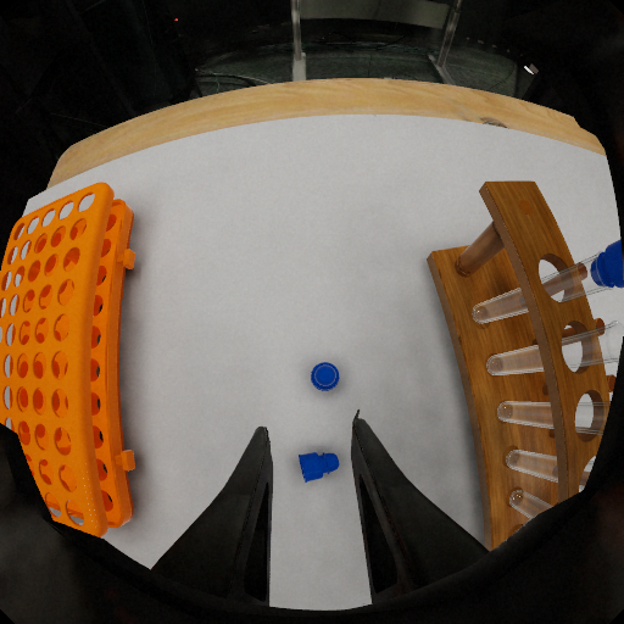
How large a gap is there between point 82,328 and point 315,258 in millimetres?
149

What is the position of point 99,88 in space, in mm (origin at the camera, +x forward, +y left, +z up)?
(769, 902, 949)

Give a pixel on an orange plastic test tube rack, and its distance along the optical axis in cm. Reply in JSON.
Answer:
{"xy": [68, 469], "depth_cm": 13.9}

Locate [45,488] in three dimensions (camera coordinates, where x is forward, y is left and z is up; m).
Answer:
(0.107, 0.165, -0.109)

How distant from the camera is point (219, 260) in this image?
0.187 meters

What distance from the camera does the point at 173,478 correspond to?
152 millimetres

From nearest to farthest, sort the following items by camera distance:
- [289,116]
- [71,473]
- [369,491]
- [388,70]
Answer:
[369,491] → [71,473] → [289,116] → [388,70]

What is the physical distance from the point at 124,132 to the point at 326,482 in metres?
0.404

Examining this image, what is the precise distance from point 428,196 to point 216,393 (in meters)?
0.197

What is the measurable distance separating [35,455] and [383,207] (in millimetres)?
287

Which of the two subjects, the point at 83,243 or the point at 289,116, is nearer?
the point at 83,243

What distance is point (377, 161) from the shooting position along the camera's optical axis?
0.673 ft

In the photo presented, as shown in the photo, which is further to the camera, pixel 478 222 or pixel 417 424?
pixel 478 222

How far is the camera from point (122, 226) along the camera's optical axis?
0.587 feet

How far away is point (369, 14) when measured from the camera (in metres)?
0.831

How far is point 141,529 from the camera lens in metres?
0.141

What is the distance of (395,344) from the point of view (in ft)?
0.557

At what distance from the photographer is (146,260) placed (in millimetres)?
190

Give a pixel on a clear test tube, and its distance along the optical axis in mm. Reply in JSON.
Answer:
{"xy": [536, 411], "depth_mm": 107}
